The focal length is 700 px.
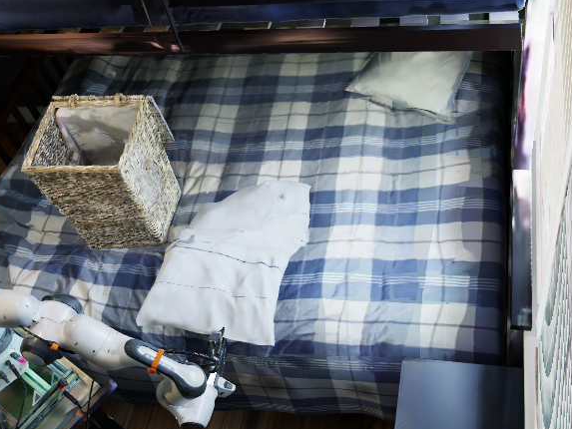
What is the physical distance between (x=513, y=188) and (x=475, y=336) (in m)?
0.487

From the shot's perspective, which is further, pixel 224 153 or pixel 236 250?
pixel 224 153

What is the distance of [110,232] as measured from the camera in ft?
8.530

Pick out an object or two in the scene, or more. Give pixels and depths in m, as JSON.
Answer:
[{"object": "wicker laundry basket", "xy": [130, 150], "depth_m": 2.295}, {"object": "pale pillow", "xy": [431, 69], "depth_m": 2.777}, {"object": "white bedding", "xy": [236, 283], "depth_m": 2.336}]

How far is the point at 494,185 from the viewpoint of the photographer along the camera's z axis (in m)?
2.516

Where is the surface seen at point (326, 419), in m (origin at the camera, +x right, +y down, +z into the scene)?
(0.165, 0.828, 2.837)

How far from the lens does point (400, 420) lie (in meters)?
2.080

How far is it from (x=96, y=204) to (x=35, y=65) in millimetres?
1119

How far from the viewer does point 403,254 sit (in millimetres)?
2405

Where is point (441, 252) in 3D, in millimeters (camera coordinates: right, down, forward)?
(526, 130, 2382)

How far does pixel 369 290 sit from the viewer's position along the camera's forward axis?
2.342 metres

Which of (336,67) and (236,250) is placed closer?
(236,250)

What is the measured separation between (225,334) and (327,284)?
1.271 ft

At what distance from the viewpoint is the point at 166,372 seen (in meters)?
1.941

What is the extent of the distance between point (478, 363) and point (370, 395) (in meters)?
0.418

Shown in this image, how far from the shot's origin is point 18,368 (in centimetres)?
229.4

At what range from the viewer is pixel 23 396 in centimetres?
228.8

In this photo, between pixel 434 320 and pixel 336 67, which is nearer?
pixel 434 320
